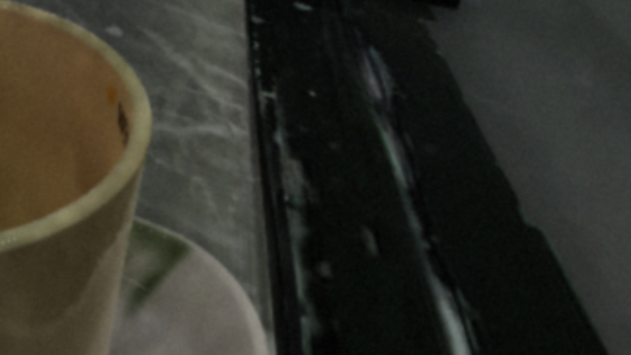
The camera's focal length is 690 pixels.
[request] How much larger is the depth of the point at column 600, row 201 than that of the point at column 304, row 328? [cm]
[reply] Around 11.0 centimetres
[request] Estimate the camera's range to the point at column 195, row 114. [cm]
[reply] Around 31.1 centimetres
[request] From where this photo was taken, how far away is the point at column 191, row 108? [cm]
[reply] Around 31.4 centimetres
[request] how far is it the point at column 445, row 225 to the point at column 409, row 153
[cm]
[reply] Around 4.6 centimetres
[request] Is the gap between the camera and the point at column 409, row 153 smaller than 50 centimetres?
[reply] Yes
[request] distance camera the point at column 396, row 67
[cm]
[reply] Around 39.3 centimetres
